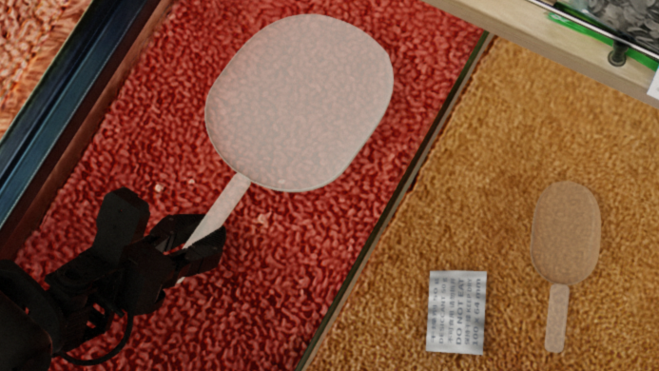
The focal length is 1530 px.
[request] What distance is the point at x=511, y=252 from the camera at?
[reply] Roughly 1.8m.
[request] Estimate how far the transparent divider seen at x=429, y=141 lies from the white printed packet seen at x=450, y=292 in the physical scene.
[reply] Roughly 0.2m.
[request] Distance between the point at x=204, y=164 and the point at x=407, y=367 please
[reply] Roughly 0.4m.
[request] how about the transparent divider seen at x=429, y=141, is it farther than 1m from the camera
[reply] Yes.
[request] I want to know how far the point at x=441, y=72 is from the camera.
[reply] Roughly 1.9m.
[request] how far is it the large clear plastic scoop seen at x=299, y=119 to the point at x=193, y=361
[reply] Roughly 0.3m.
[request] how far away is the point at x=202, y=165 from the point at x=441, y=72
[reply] Roughly 0.3m.
